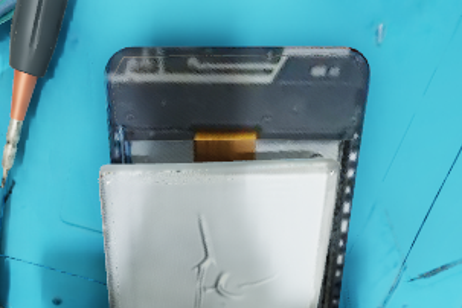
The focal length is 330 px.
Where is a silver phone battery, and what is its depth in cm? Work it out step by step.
Pixel: (243, 253)
Edge pixels: (109, 302), (318, 295)
Apparent size = √((318 − 109)² + (302 − 295)²) = 209 px
True size ≈ 5.9 cm
Depth = focal length × true size ÷ apparent size = 330 × 5.9 ÷ 209 = 9.3 cm
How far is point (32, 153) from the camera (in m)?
0.11
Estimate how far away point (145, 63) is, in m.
0.09
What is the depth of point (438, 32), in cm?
9.3
